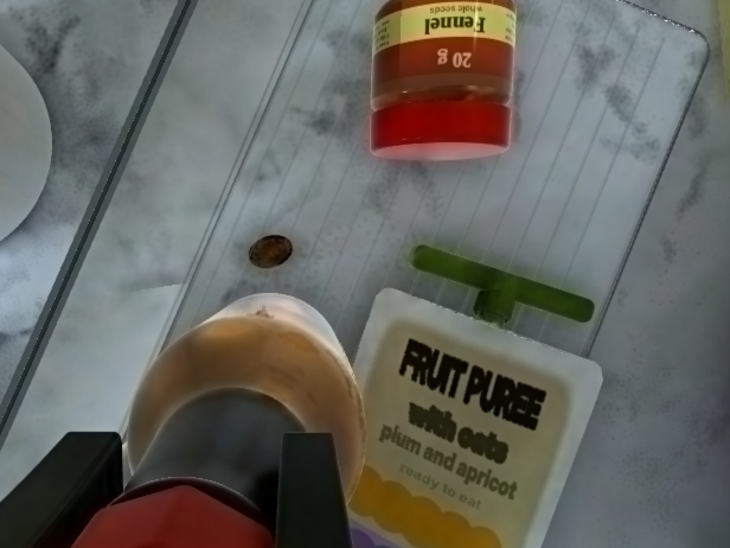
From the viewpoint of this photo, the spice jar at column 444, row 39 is 196 mm away.
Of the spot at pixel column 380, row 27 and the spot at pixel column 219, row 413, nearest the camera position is the spot at pixel column 219, row 413.
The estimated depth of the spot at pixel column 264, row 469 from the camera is 87 mm.
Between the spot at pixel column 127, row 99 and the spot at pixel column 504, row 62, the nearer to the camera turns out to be the spot at pixel column 504, row 62.
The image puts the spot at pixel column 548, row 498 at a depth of 229 mm.
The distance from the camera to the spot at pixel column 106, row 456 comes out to 81 mm.
